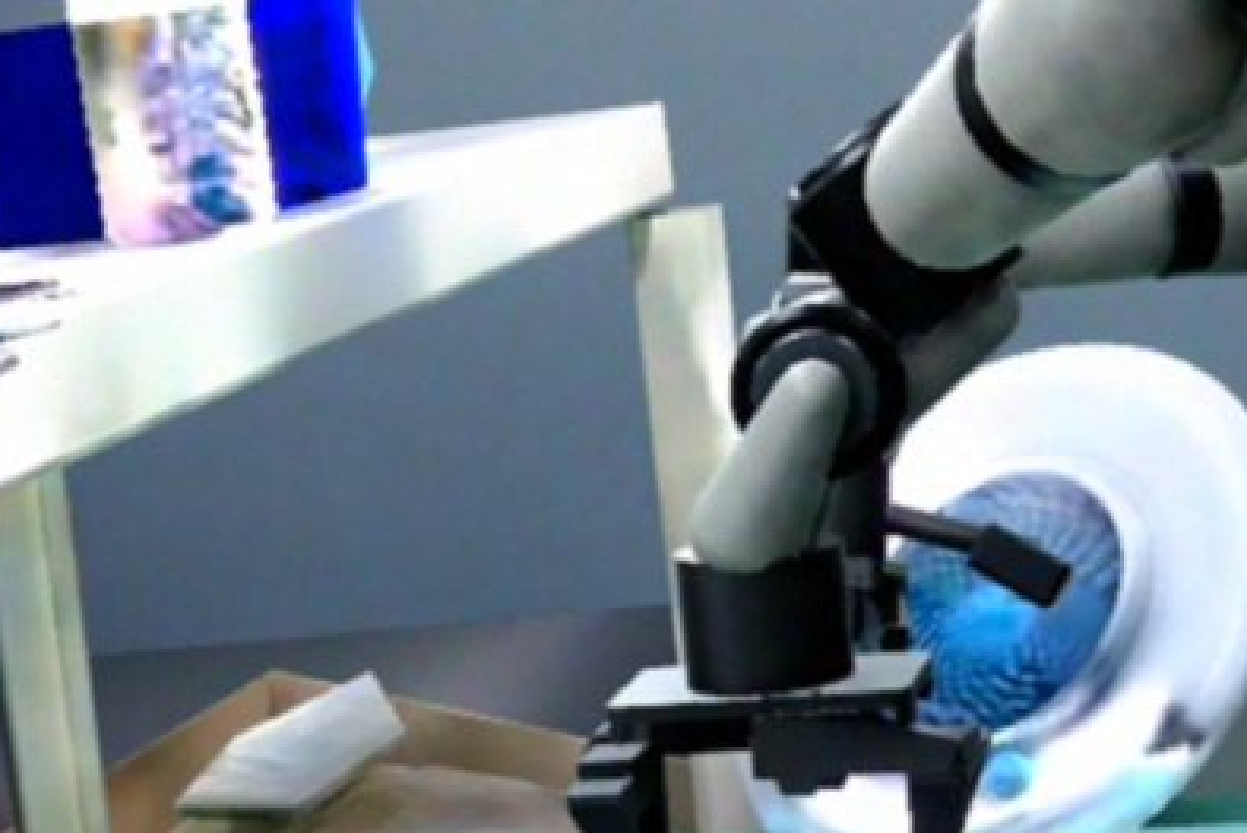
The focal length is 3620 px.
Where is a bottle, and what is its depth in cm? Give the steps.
Pixel: (194, 87)
Endpoints: (88, 128), (258, 101)
Size in the image = sqrt((258 - 88)**2 + (128 - 101)**2) = 172 px
Actual size ~ 6.7 cm
Depth = focal length * actual size / size in the image = 3620 * 6.7 / 172 = 141.0 cm
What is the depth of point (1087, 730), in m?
1.915
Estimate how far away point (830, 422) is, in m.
1.156
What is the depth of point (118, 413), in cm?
124.9
